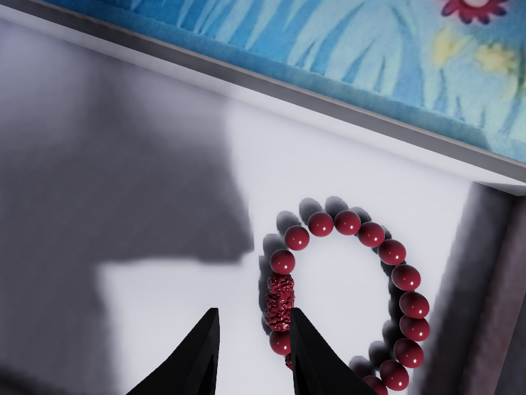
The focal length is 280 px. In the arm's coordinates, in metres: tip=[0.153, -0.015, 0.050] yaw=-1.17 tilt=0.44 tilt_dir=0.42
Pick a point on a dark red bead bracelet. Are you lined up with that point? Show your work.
Dark red bead bracelet: at (399, 376)
Going straight down, the gripper lands at: (255, 294)
Gap right in the image ≈ 0.063 m
Gap up in the image ≈ -0.032 m
Image right, in the arm's axes = (cos(yaw), sin(yaw)) = (cos(-1.17), sin(-1.17)) = (0.390, -0.921)
Image up, in the arm's axes = (-sin(yaw), cos(yaw)) = (0.921, 0.390)
Move = gap right × image right + gap up × image up = 0.063 × (0.390, -0.921) + (-0.032) × (0.921, 0.390) = (-0.005, -0.071) m
Target = tip + move = (0.153, -0.015) + (-0.005, -0.071) = (0.148, -0.086) m
Length of the move = √((-0.005)² + (-0.071)²) = 0.071 m
Lined up (within 0.02 m)? 0.071 ≥ 0.02, so no
